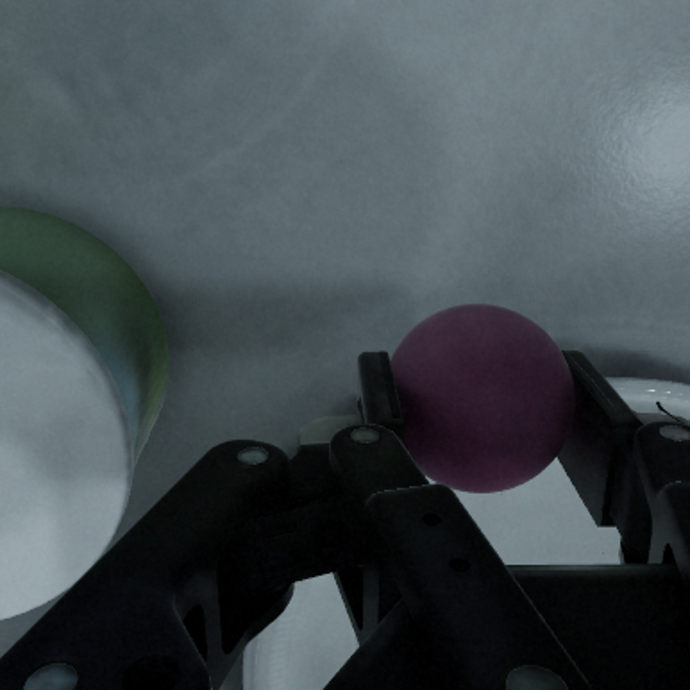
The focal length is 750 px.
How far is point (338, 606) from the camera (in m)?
0.271
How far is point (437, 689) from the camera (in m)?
0.079
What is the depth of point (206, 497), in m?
0.108
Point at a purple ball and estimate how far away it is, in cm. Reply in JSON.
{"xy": [460, 394], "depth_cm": 14.2}
